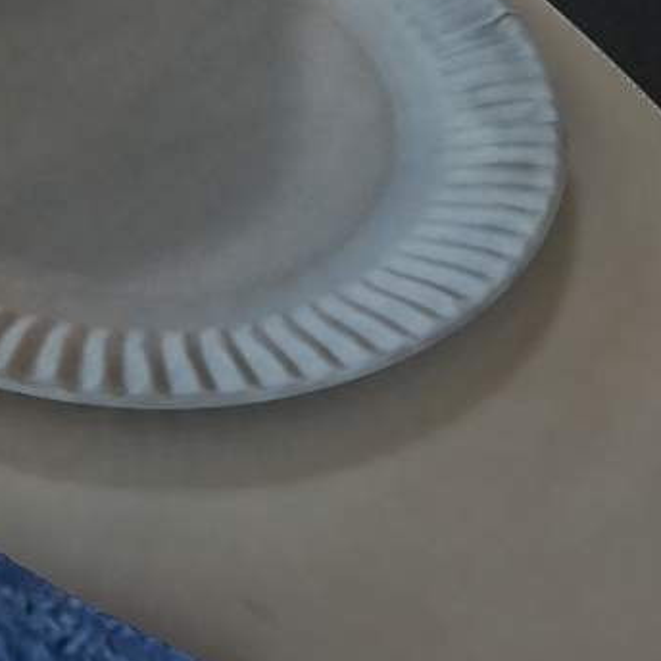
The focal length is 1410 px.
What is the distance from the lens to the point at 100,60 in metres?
0.359

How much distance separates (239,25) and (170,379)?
0.133m

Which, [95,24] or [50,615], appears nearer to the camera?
[50,615]

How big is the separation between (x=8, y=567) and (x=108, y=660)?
2.3 cm

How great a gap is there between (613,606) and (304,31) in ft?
0.588

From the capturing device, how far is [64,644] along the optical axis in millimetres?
235

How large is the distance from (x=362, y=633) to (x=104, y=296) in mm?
93

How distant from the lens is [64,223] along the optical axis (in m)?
0.321

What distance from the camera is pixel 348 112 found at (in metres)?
0.367

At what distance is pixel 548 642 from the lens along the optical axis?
284mm

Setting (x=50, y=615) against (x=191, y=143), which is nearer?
(x=50, y=615)

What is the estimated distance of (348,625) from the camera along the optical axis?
0.277 metres

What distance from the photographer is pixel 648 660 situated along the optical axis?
28.6 cm

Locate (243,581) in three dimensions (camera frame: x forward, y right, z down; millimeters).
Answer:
(278, -17, 49)

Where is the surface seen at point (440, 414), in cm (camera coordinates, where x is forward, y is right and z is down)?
(31.5, 2.5, 1.9)

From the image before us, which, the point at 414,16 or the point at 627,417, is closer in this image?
the point at 627,417

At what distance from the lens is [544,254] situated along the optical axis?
0.354 m
